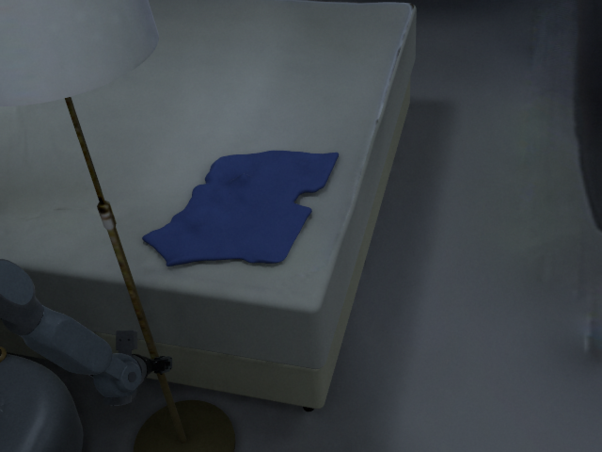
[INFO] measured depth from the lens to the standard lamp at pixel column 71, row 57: 1.2 metres
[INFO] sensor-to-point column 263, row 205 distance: 2.0 metres
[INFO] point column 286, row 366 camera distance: 1.9 metres
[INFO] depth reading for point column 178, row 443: 2.1 metres
